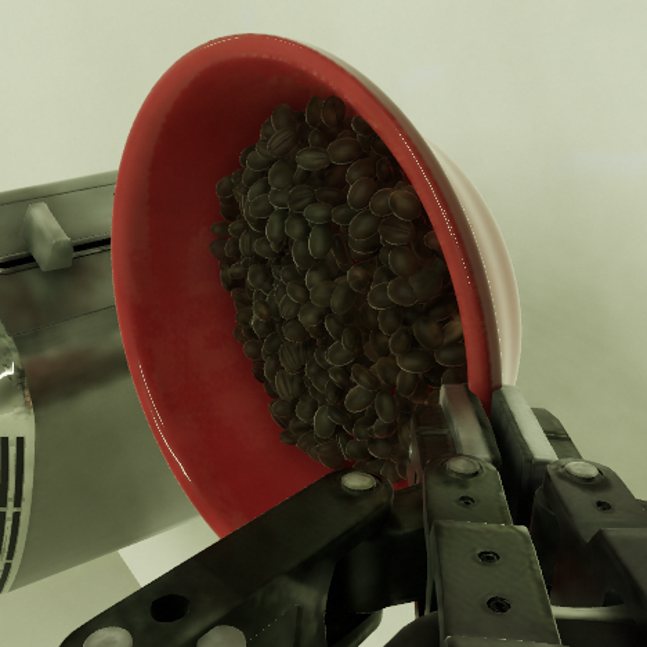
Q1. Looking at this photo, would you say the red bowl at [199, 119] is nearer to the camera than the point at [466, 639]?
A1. nope

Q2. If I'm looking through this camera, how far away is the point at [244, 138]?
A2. about 244 millimeters

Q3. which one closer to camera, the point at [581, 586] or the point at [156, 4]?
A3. the point at [581, 586]

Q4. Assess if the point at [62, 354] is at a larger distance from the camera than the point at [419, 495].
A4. yep

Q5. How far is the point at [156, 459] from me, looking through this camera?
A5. about 391 millimeters

